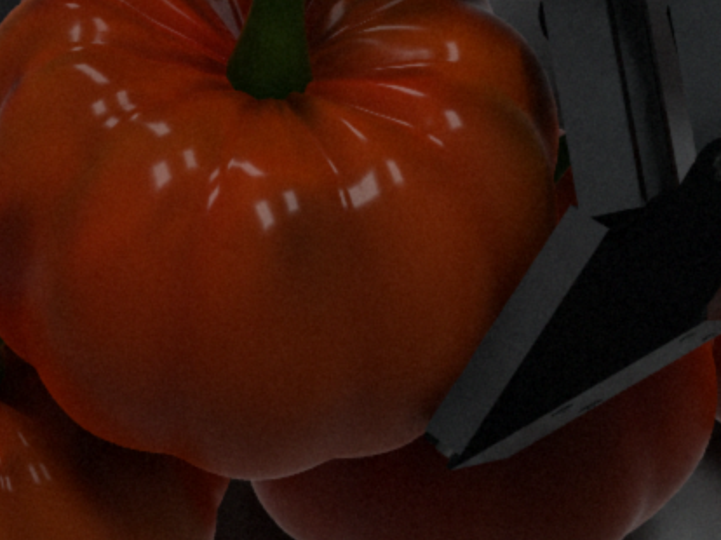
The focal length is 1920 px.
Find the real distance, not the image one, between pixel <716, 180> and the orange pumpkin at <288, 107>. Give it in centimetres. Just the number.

5.6

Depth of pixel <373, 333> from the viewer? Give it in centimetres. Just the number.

24.8

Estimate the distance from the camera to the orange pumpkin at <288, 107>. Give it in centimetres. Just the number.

25.7

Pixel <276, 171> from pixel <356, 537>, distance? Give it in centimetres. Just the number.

9.2

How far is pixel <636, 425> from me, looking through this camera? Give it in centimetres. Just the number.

30.9

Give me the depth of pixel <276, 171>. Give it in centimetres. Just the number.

24.3

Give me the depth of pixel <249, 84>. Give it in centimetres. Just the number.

25.7

